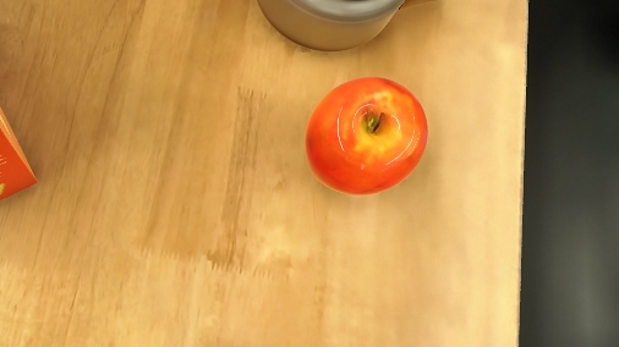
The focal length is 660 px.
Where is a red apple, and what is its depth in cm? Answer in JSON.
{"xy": [371, 126], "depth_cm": 40.6}
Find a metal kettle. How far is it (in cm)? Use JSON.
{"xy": [340, 15], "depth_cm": 44.1}
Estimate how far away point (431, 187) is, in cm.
47.9
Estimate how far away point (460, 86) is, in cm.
50.5
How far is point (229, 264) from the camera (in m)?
0.445
